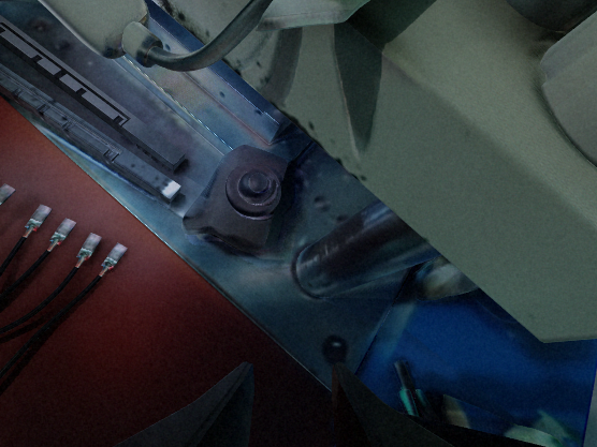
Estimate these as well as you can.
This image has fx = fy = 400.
What's the camera depth reading for the black cable at column 8, row 190, in cm?
=> 25.9 cm.
Depth of point column 67, row 86 from the viewer, in cm?
=> 28.6 cm.
For this image, determine the depth of point column 303, row 279. Answer in cm.
=> 31.9 cm.
